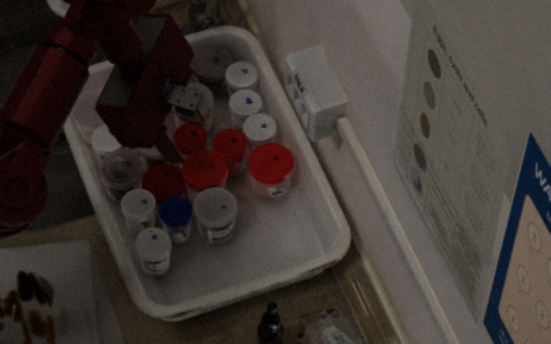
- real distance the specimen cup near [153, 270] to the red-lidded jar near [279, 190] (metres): 0.19
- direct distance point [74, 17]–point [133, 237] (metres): 0.40
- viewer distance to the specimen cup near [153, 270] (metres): 2.19
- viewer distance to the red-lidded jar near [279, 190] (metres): 2.24
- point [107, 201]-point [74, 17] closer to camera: point [74, 17]
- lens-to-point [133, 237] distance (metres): 2.23
